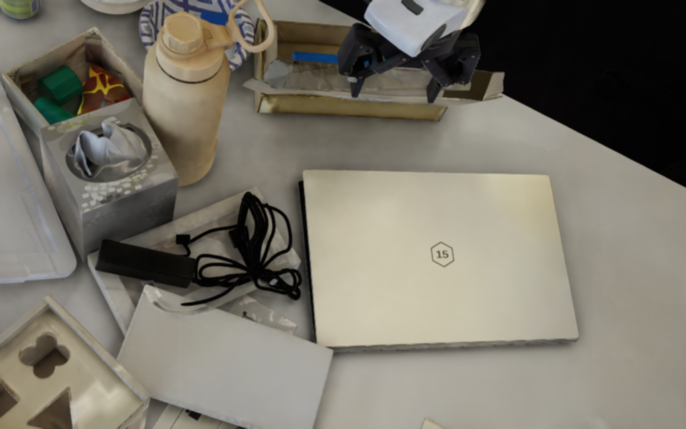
Find the distance between the silver laptop at 508,263 and the camera. Roughly is fine. -> 109 centimetres
Does the spot at 524,92 lie beyond 370 centimetres of the camera? -> no
How far back from the lens is the black power adapter at 137,256? Roughly is fine. -> 94 centimetres
Calculate the distance from the tissue box at 106,196 to the wooden shape sorter cube at 47,301. Roughly is fine. -> 13 centimetres
Tell me the distance from the camera to the tissue box at 106,196. Roughly is fine. -> 89 centimetres
Quick one: depth of the wooden shape sorter cube at 47,301? Roughly is fine. -> 81 centimetres
